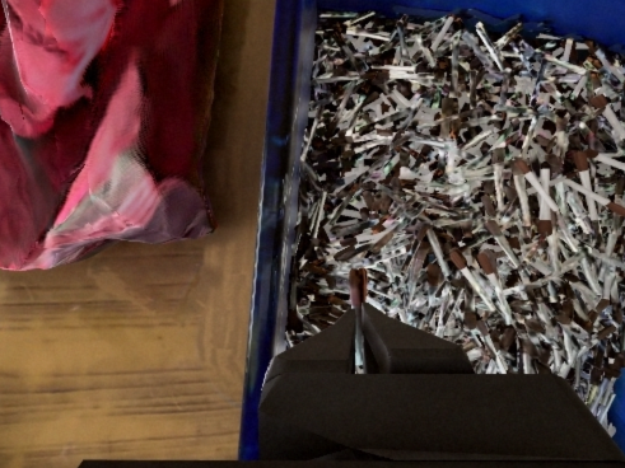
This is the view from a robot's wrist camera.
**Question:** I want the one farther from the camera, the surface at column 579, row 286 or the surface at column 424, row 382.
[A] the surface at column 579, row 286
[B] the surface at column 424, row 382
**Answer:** [A]

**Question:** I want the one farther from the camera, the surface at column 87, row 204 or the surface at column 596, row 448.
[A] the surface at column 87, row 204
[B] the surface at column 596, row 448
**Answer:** [A]

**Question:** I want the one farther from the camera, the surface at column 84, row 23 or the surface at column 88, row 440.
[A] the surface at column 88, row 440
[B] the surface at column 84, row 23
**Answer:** [A]

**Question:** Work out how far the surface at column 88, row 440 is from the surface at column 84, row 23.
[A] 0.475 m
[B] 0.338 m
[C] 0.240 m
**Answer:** [C]

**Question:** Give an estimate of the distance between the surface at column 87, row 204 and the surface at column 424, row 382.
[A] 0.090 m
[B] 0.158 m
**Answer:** [B]

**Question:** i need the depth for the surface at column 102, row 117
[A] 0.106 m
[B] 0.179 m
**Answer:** [B]

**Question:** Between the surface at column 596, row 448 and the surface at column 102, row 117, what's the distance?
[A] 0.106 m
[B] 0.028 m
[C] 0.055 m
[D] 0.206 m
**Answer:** [D]

